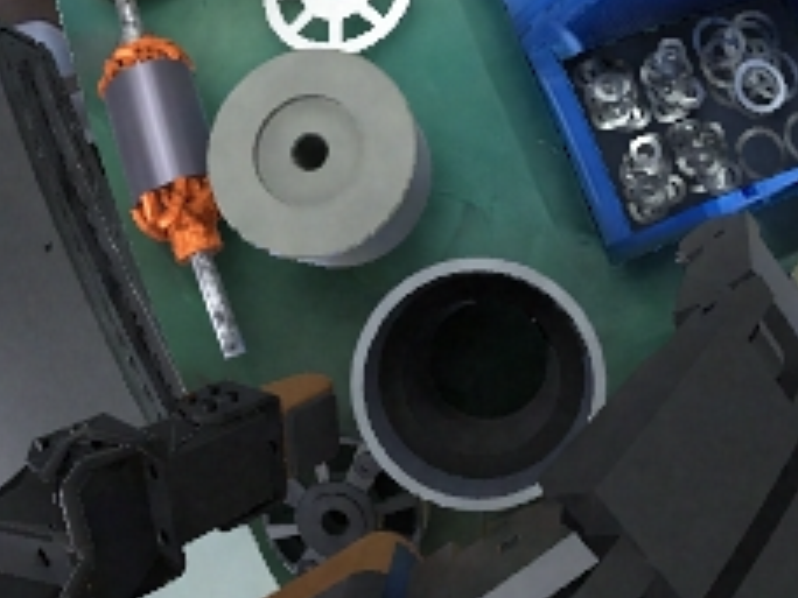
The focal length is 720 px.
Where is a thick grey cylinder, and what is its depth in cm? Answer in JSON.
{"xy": [330, 113], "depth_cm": 27.7}
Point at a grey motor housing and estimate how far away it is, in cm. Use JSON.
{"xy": [404, 323], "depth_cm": 22.6}
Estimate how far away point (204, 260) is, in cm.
30.6
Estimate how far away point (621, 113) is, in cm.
31.0
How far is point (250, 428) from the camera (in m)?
0.187
